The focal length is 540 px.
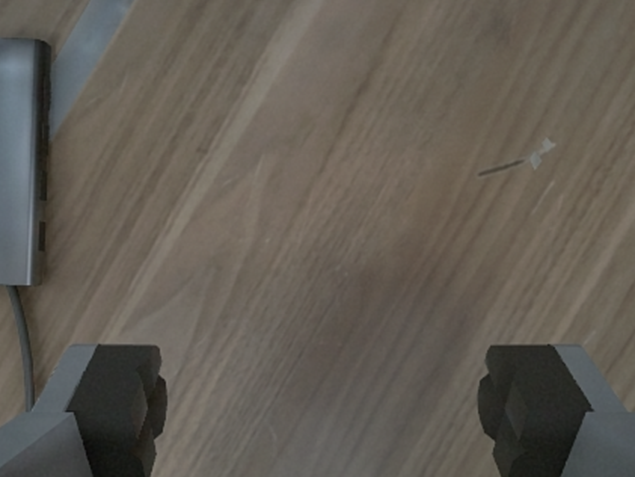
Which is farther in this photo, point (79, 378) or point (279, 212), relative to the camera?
point (279, 212)

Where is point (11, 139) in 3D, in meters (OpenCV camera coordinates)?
(-0.137, -0.044, 0.236)

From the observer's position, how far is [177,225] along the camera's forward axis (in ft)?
0.81

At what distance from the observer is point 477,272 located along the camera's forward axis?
0.25 meters

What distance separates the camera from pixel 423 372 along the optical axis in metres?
0.25

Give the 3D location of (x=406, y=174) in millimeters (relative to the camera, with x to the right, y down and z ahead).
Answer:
(41, -30, 251)

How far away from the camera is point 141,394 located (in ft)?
0.27

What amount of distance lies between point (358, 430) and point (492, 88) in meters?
0.17

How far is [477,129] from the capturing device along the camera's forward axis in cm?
25.2

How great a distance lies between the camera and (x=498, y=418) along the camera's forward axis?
0.09 meters

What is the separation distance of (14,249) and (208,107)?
10.8 cm

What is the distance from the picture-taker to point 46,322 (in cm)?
24.4

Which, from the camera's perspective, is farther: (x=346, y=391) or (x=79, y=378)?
(x=346, y=391)

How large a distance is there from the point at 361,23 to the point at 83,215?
15.8 cm

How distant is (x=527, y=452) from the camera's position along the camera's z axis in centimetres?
8.3

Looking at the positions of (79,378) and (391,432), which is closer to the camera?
(79,378)

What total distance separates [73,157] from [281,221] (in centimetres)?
10.2

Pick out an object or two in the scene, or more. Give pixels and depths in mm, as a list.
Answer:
- grey usb adapter [15,142]: 236 mm
